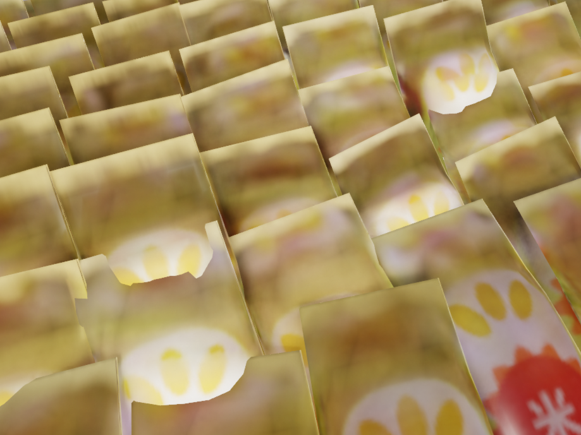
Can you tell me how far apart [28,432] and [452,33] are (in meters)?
0.177

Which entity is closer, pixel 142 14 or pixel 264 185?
pixel 264 185

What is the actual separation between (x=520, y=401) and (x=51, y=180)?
126 mm

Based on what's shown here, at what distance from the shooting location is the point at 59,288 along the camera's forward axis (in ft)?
0.357

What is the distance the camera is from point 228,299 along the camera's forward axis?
0.367ft

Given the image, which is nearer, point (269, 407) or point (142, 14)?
point (269, 407)

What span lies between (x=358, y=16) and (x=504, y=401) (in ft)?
0.468

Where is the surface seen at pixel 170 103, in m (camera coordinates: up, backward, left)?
(0.039, -0.152, 0.041)

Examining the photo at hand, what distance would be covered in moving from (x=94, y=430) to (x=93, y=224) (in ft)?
0.164

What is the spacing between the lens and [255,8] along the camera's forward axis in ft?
0.630

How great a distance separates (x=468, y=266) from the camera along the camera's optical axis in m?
0.119

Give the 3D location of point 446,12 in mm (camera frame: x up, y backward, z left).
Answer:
(77, -166, -59)

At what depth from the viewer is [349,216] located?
13.0 cm

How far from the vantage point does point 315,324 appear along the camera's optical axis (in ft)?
0.355

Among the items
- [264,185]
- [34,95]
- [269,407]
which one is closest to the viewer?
[269,407]

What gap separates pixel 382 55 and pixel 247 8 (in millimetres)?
63

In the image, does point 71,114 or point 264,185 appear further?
point 71,114

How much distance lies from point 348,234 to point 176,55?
113 mm

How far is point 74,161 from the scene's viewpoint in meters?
0.143

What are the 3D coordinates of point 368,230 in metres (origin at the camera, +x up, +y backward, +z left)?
(-0.004, -0.135, -0.024)

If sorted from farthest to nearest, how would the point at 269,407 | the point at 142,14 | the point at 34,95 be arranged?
the point at 142,14, the point at 34,95, the point at 269,407

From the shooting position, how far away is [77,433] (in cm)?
9.3

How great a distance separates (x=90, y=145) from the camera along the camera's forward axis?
5.70 inches
